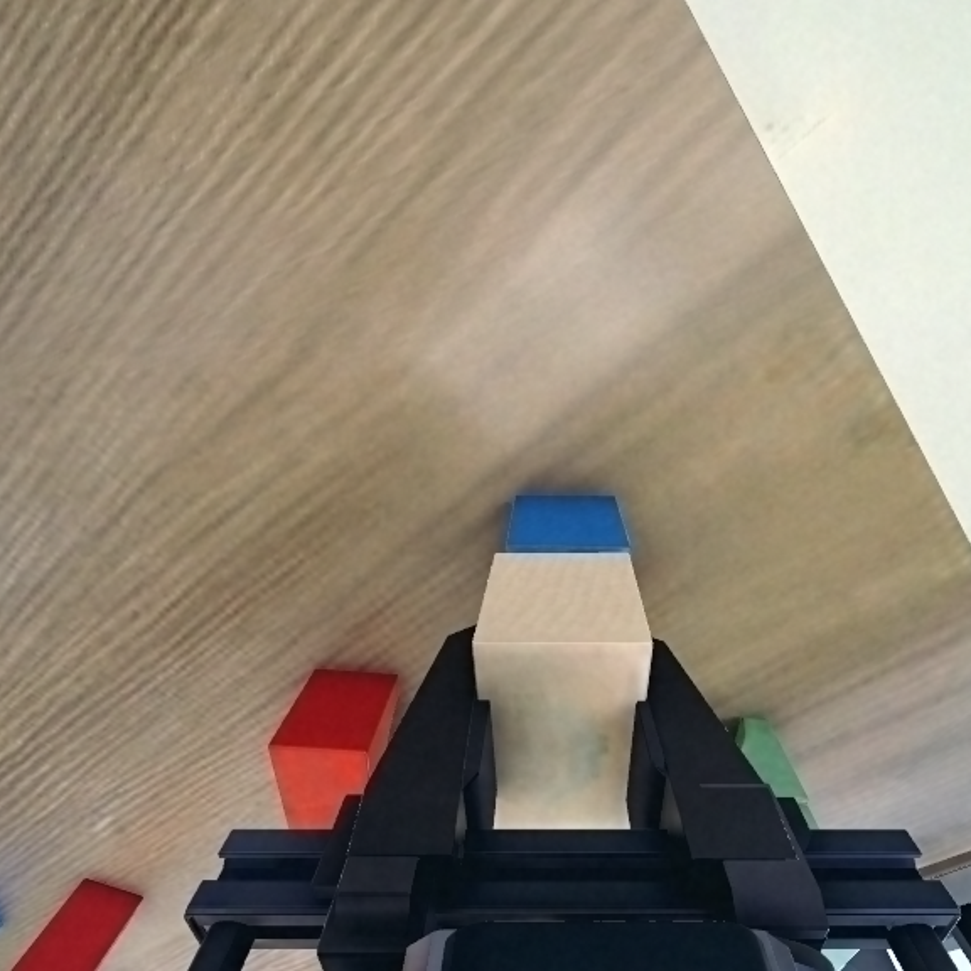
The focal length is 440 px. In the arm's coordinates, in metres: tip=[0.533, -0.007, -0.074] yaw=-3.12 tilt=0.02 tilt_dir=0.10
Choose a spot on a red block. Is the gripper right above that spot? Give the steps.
Red block: at (81, 943)
Going straight down, the gripper lands at: (558, 632)
Gap right in the image ≈ -0.210 m
Gap up in the image ≈ -0.189 m
Image right, in the arm's axes = (cos(yaw), sin(yaw)) = (cos(-3.12), sin(-3.12)) = (-1.000, -0.022)
Image up, in the arm's axes = (-sin(yaw), cos(yaw)) = (0.022, -1.000)
Move = gap right · image right + gap up · image up = -0.210 · (-1.000, -0.022) + (-0.189) · (0.022, -1.000) = (0.206, 0.194) m
Target = tip + move = (0.533, -0.007) + (0.206, 0.194) = (0.739, 0.187) m
Distance to move = √(0.206² + 0.194²) = 0.283 m
Lined up (within 0.02 m)? 0.283 ≥ 0.02, so no
